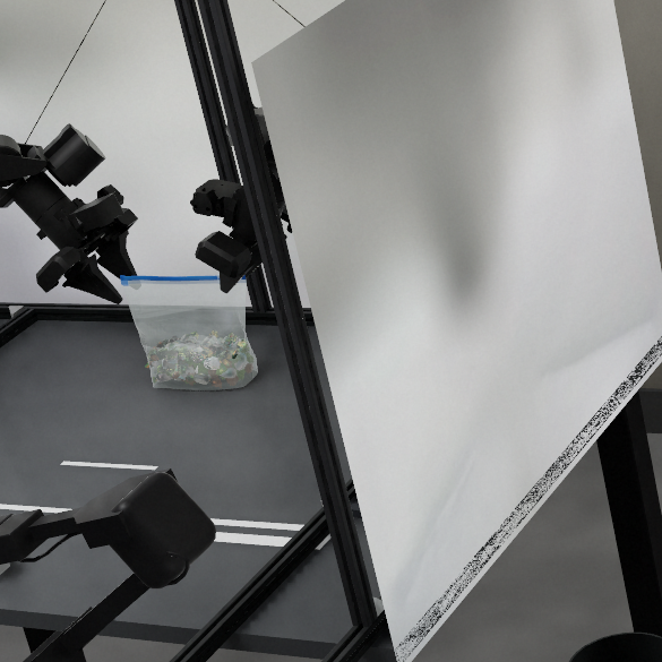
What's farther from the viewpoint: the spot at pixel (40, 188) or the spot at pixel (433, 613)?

The spot at pixel (40, 188).

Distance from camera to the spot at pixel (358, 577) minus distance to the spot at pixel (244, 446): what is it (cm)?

-54 cm.

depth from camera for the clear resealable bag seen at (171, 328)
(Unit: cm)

294 cm.

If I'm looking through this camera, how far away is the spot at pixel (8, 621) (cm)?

252 cm.

